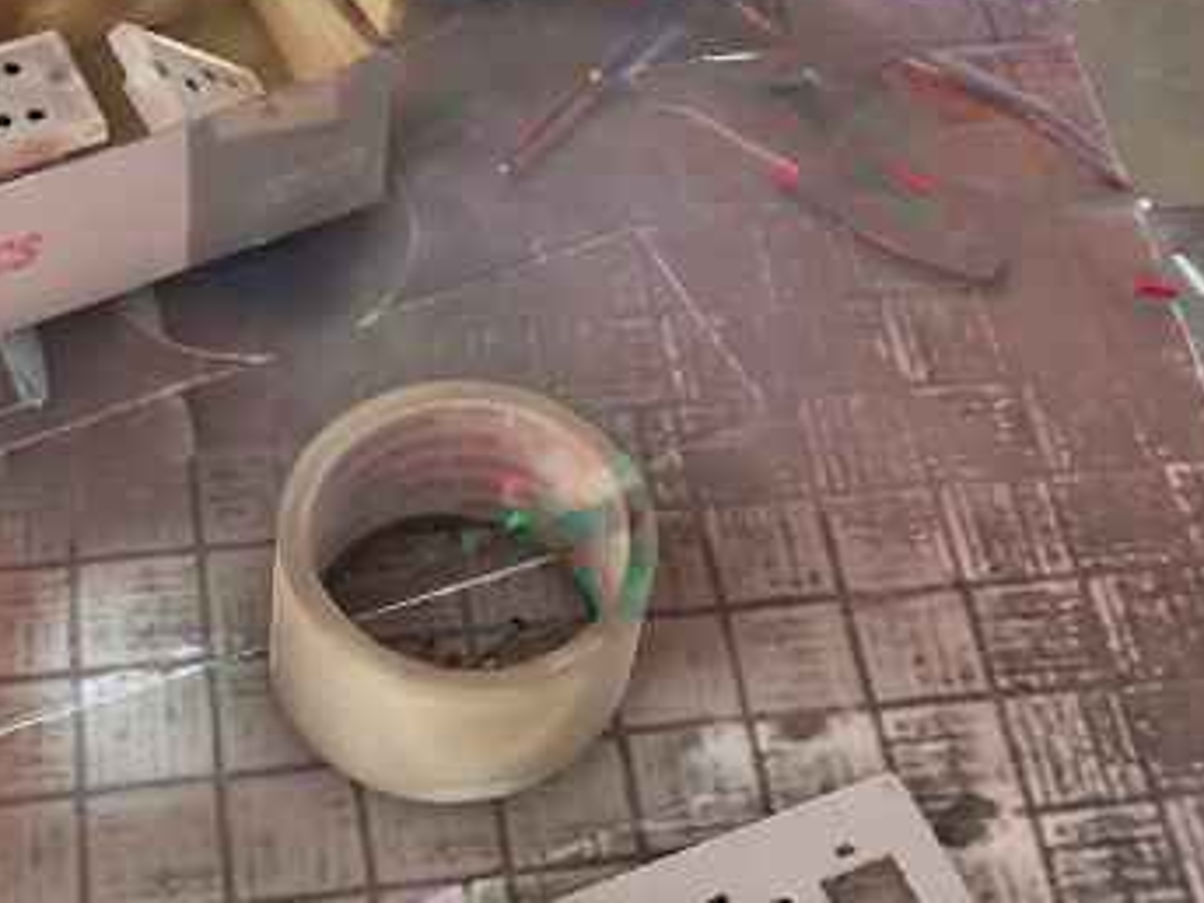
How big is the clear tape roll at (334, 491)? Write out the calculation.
Physical size: about 10.4 cm
Edge pixels: (450, 800), (477, 378)
Apparent size = sqrt((477 - 450)^2 + (800 - 378)^2) = 423 px
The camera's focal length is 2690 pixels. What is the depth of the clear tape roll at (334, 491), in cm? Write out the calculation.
Distance from the camera = focal length * physical size / apparent size = 2690 * 10.4 / 423 = 66.1 cm
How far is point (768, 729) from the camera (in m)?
0.690
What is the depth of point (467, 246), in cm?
79.0
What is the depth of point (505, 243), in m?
0.793
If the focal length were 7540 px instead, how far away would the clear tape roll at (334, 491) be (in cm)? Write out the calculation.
Distance from the camera = focal length * physical size / apparent size = 7540 * 10.4 / 423 = 185.4 cm
